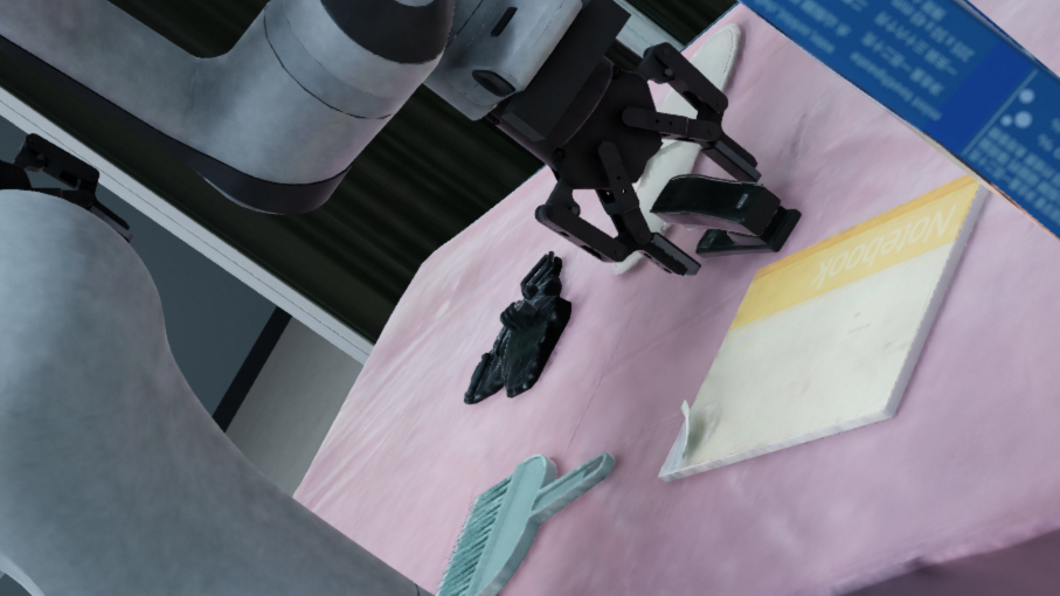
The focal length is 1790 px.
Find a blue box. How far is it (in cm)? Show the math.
Pixel: (909, 48)
Opposite edges: (890, 115), (976, 8)
Size in pixels = √((976 − 890)² + (115 − 8)²) = 137 px
Real size ≈ 5.1 cm
Distance = focal length × real size / size in pixels = 1790 × 5.1 / 137 = 66.6 cm
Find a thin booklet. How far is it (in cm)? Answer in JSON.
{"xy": [816, 319], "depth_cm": 96.3}
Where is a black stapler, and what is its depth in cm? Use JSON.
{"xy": [736, 212], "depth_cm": 108.9}
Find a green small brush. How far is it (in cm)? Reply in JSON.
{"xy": [517, 497], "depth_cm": 120.7}
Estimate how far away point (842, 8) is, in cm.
66.7
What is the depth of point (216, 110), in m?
1.018
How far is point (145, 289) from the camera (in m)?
0.642
